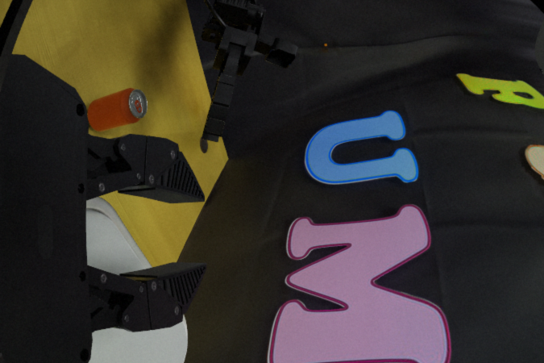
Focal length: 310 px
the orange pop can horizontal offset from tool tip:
left by 252 mm
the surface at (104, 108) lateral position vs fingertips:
left by 291 mm
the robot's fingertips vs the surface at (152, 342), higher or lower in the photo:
higher
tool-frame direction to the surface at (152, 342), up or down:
down
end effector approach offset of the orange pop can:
212 mm
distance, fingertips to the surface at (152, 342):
120 mm
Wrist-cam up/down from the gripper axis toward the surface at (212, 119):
up
